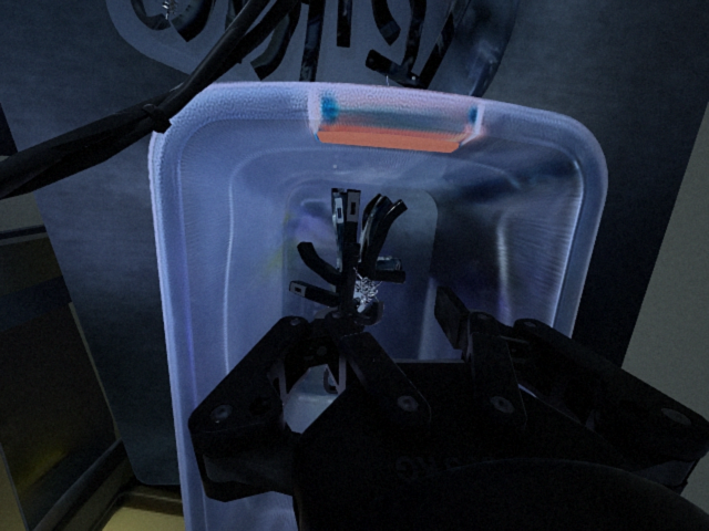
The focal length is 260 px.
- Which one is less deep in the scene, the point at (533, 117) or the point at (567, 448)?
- Comparing the point at (533, 117) and the point at (567, 448), the smaller distance from the camera belongs to the point at (567, 448).
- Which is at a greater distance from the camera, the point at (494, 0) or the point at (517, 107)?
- Looking at the point at (494, 0) and the point at (517, 107), the one further back is the point at (494, 0).
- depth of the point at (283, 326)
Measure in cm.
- Measured from the camera, the point at (283, 326) is 10.9 centimetres away.
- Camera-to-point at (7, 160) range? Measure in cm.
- The camera is separated from the point at (7, 160) by 6.1 centimetres.
